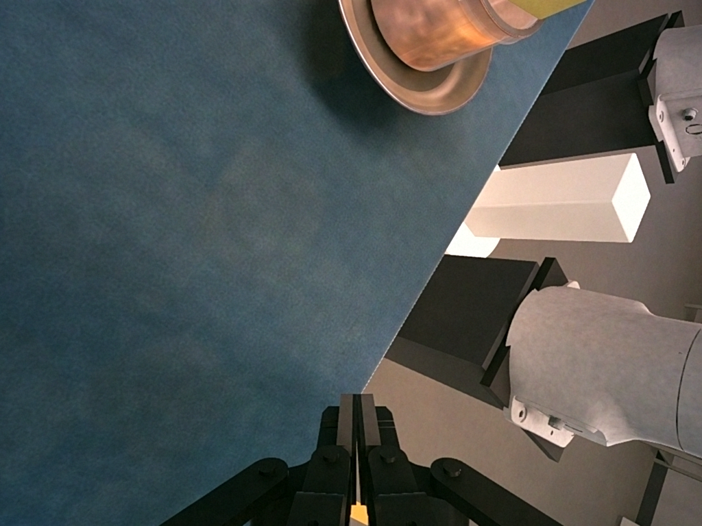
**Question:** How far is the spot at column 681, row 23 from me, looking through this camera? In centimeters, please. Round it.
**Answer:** Approximately 59 cm.

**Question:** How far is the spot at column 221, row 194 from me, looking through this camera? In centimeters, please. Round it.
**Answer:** Approximately 23 cm.

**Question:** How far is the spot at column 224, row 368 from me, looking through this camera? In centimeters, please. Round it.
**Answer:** Approximately 24 cm.

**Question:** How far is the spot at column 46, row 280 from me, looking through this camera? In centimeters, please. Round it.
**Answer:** Approximately 18 cm.

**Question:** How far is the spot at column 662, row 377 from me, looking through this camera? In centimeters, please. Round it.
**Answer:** Approximately 31 cm.

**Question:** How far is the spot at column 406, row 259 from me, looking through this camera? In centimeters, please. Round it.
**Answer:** Approximately 32 cm.

